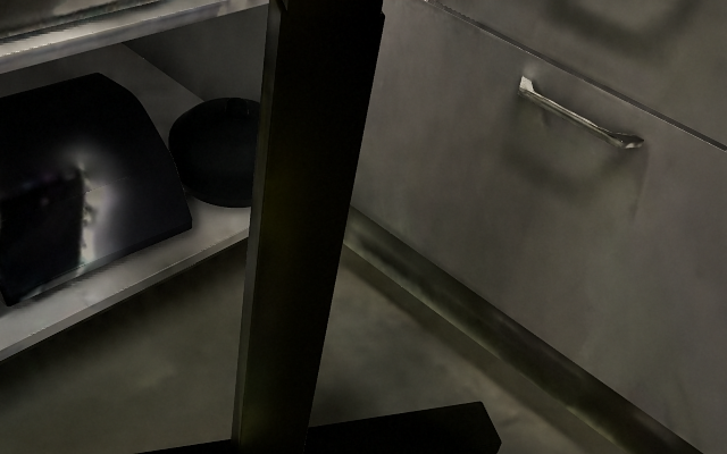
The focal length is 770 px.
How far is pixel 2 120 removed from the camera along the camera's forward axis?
1.011 m

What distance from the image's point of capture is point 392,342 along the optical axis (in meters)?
1.215

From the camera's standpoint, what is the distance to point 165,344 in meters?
1.144

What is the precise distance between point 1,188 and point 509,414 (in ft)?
2.491

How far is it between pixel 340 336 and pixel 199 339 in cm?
21.5

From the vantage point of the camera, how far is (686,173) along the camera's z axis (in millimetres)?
868

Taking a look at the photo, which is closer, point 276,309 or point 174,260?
point 276,309

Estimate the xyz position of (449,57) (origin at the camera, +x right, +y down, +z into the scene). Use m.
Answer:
(0.115, -0.227, 1.034)

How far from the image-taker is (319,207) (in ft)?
2.193

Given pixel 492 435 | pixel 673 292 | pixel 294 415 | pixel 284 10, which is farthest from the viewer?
pixel 492 435

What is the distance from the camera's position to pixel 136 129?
1083 mm

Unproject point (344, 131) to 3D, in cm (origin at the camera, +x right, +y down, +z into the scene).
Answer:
(-1.5, -7.7, 62.4)

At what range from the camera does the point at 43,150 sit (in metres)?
1.003

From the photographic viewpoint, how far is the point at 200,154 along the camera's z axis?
1.144 metres

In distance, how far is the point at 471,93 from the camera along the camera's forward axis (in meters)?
1.032

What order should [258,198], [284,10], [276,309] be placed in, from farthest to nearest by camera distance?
1. [276,309]
2. [258,198]
3. [284,10]

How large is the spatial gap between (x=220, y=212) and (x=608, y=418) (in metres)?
0.647

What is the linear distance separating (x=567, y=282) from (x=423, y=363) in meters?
0.271

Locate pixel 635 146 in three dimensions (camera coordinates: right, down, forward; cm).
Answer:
(31.3, -9.2, 89.1)

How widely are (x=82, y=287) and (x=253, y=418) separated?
0.339m

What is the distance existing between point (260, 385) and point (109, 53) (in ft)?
3.106

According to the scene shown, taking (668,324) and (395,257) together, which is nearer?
(668,324)

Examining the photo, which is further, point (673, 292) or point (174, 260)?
point (174, 260)
